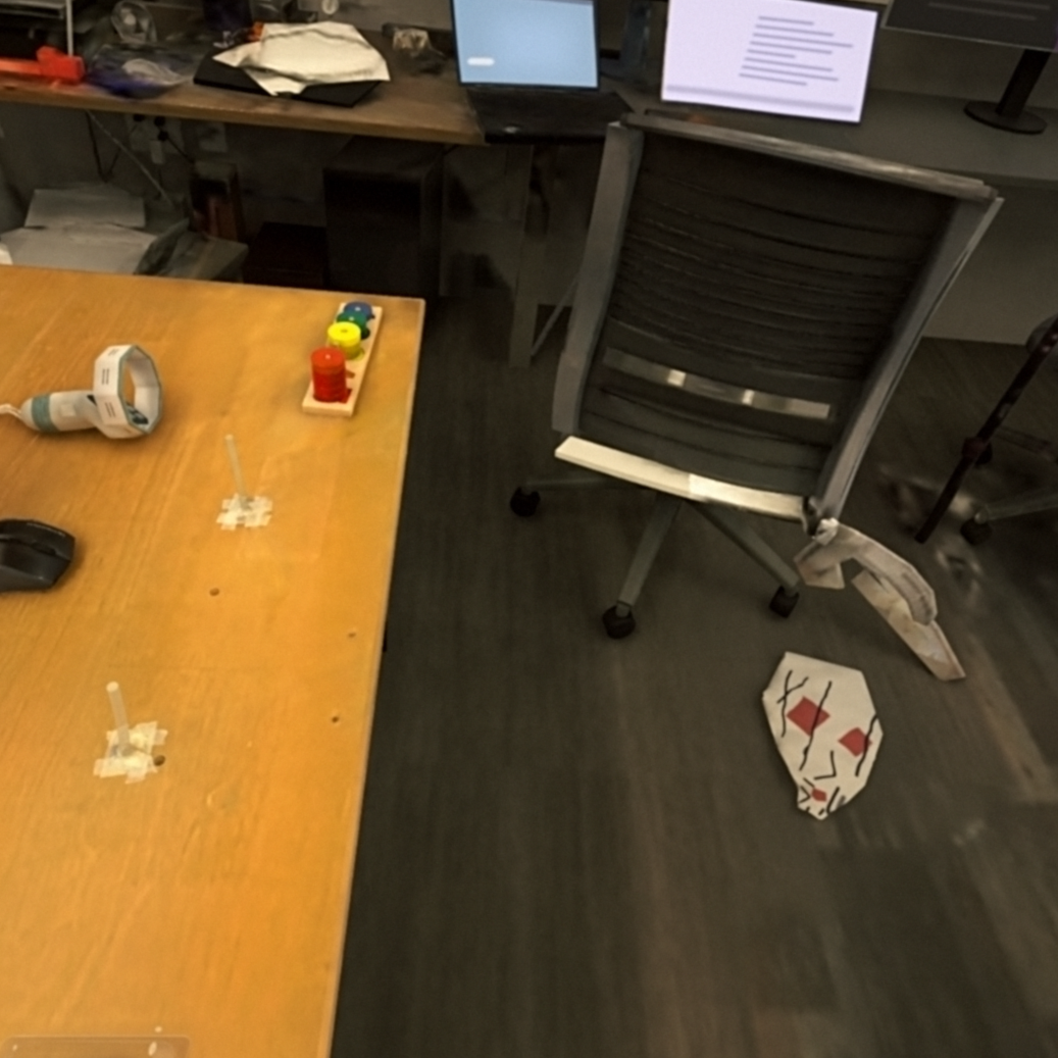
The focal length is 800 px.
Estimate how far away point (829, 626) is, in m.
1.721
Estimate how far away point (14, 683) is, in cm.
63.6
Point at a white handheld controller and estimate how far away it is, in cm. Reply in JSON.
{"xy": [77, 407], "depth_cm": 81.9}
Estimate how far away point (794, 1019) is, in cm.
117.8
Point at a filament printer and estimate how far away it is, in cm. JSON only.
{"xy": [45, 24], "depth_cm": 152.8}
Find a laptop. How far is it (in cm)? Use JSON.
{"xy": [557, 101], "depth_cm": 167.1}
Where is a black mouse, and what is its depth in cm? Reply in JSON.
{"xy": [26, 548], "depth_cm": 69.1}
